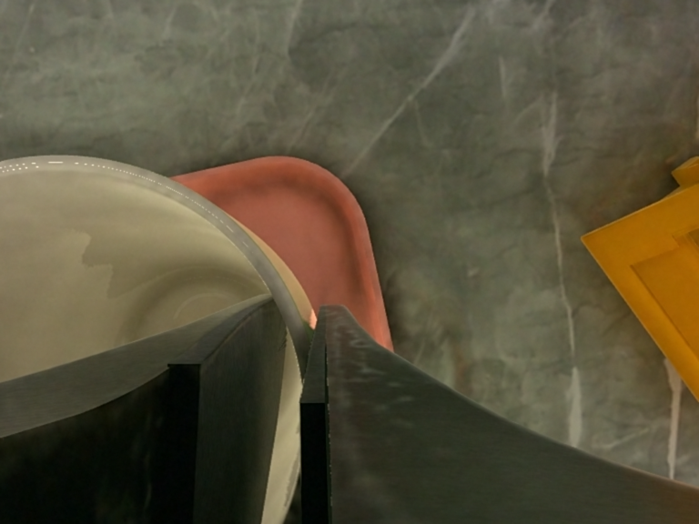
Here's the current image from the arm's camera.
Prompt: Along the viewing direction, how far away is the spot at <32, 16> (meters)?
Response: The spot at <32, 16> is at a depth of 0.202 metres.

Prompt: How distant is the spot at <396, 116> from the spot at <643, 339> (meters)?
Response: In the real scene, the spot at <643, 339> and the spot at <396, 116> are separated by 0.134 metres, point to point.

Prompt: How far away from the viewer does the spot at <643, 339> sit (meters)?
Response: The spot at <643, 339> lies at roughly 0.199 metres from the camera.

